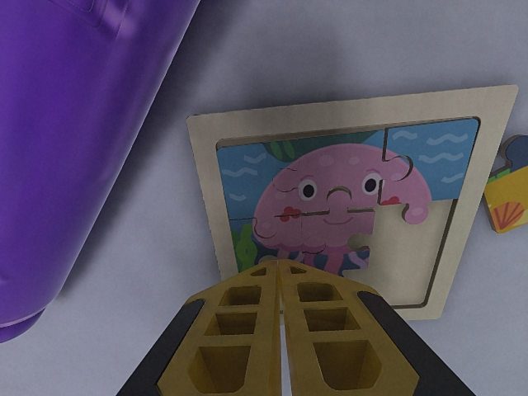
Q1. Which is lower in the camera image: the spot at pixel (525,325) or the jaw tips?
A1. The spot at pixel (525,325)

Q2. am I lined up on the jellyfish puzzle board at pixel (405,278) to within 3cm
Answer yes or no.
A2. No

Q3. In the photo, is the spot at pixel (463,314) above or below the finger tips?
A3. Below

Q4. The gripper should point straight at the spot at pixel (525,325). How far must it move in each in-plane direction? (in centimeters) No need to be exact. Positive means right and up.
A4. [14, -5]

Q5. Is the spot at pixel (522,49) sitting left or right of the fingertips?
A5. right

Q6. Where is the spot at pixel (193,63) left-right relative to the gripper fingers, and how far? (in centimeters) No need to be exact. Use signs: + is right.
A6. -3

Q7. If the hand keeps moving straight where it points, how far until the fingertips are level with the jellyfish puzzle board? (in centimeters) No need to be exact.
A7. 1

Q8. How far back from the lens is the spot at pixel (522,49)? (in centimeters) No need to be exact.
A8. 7

